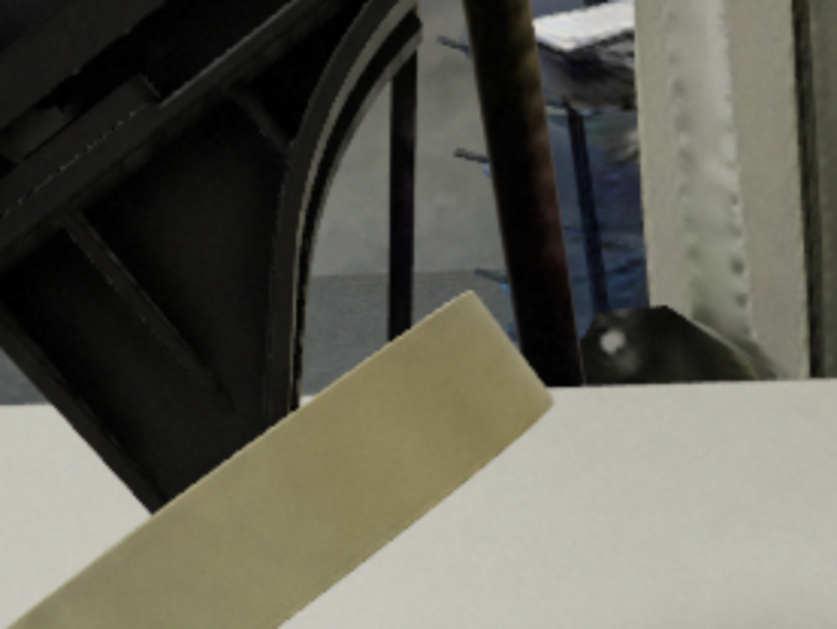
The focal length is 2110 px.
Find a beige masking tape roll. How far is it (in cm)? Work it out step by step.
Position in the image: (231, 600)
Edges: (193, 485), (291, 616)
Span in the image = sqrt((291 - 193)^2 + (616 - 485)^2) = 164 px
Actual span ≈ 2.4 cm
Depth = focal length * actual span / span in the image = 2110 * 2.4 / 164 = 30.9 cm
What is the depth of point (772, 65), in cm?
117.5
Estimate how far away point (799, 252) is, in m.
1.230
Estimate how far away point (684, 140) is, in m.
1.248
